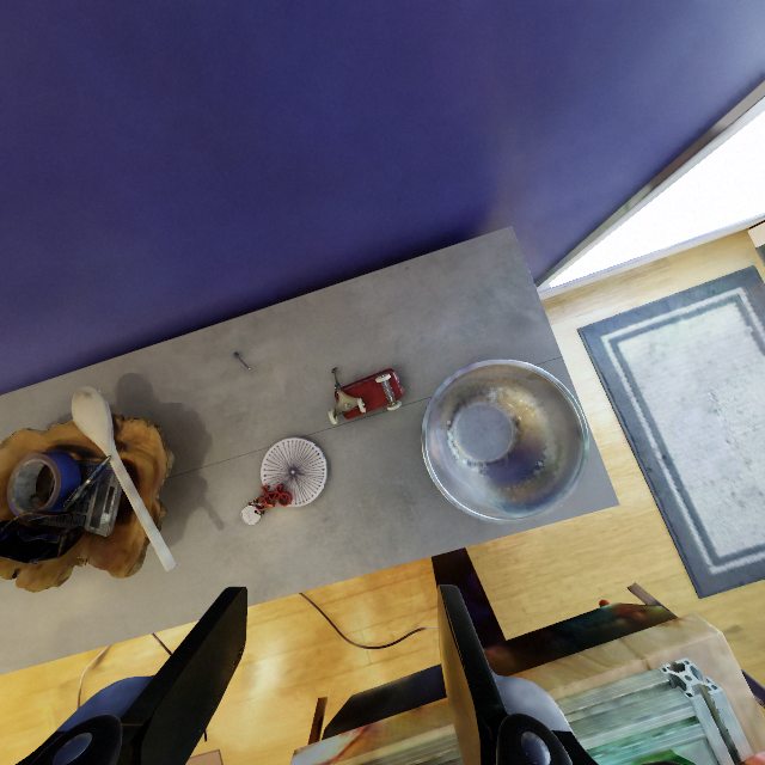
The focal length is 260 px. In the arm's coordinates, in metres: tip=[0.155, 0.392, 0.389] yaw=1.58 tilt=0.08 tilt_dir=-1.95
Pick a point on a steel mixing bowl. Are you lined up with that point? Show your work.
Steel mixing bowl: at (520, 435)
Spot straight below the gripper: (388, 450)
Offset right in the picture ≈ 0.193 m
Offset up in the picture ≈ 0.024 m
Picture right, in the arm's axes = (cos(yaw), sin(yaw)) = (cos(1.58), sin(1.58)) = (-0.009, 1.000)
Picture up, in the arm's axes = (-sin(yaw), cos(yaw)) = (-1.000, -0.009)
Move = offset right × picture right + offset up × picture up = 0.193 × (-0.009, 1.000) + 0.024 × (-1.000, -0.009) = (-0.026, 0.193) m
New position = tip + move = (0.155, 0.392) + (-0.026, 0.193) = (0.129, 0.585) m
Length of the move = √((-0.026)² + 0.193²) = 0.195 m
Lined up (within 0.02 m)? 0.195 ≥ 0.02, so no
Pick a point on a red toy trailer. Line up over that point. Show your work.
Red toy trailer: at (362, 391)
Spot straight below the gripper: (388, 450)
Offset right in the picture ≈ -0.036 m
Offset up in the picture ≈ 0.088 m
Picture right, in the arm's axes = (cos(yaw), sin(yaw)) = (cos(1.58), sin(1.58)) = (-0.009, 1.000)
Picture up, in the arm's axes = (-sin(yaw), cos(yaw)) = (-1.000, -0.009)
Move = offset right × picture right + offset up × picture up = -0.036 × (-0.009, 1.000) + 0.088 × (-1.000, -0.009) = (-0.088, -0.037) m
New position = tip + move = (0.155, 0.392) + (-0.088, -0.037) = (0.067, 0.355) m
Length of the move = √((-0.088)² + (-0.037)²) = 0.095 m
Lined up before moving (within 0.02 m)? 0.095 ≥ 0.02, so no
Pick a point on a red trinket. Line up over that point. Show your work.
Red trinket: at (262, 502)
Spot straight below the gripper: (388, 450)
Offset right in the picture ≈ -0.190 m
Offset up in the picture ≈ -0.077 m
Picture right, in the arm's axes = (cos(yaw), sin(yaw)) = (cos(1.58), sin(1.58)) = (-0.009, 1.000)
Picture up, in the arm's axes = (-sin(yaw), cos(yaw)) = (-1.000, -0.009)
Move = offset right × picture right + offset up × picture up = -0.190 × (-0.009, 1.000) + (-0.077) × (-1.000, -0.009) = (0.079, -0.189) m
New position = tip + move = (0.155, 0.392) + (0.079, -0.189) = (0.234, 0.203) m
Length of the move = √(0.079² + (-0.189)²) = 0.205 m
Lined up before moving (within 0.02 m)? 0.205 ≥ 0.02, so no
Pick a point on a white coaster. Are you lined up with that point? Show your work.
White coaster: at (310, 477)
Spot straight below the gripper: (388, 450)
Offset right in the picture ≈ -0.119 m
Offset up in the picture ≈ -0.041 m
Picture right, in the arm's axes = (cos(yaw), sin(yaw)) = (cos(1.58), sin(1.58)) = (-0.009, 1.000)
Picture up, in the arm's axes = (-sin(yaw), cos(yaw)) = (-1.000, -0.009)
Move = offset right × picture right + offset up × picture up = -0.119 × (-0.009, 1.000) + (-0.041) × (-1.000, -0.009) = (0.042, -0.119) m
New position = tip + move = (0.155, 0.392) + (0.042, -0.119) = (0.197, 0.273) m
Length of the move = √(0.042² + (-0.119)²) = 0.126 m
Lined up (within 0.02 m)? 0.126 ≥ 0.02, so no
